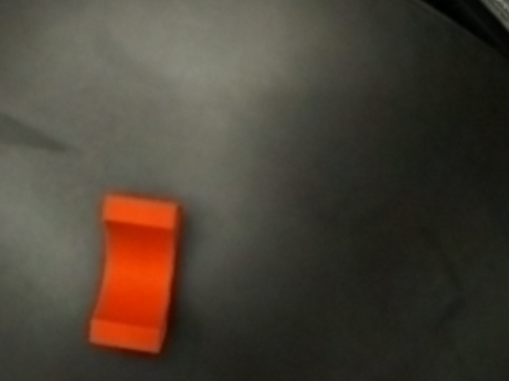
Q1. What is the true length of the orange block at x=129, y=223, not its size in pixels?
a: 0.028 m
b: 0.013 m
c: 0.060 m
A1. c

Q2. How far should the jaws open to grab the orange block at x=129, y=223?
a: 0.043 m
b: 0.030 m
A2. b

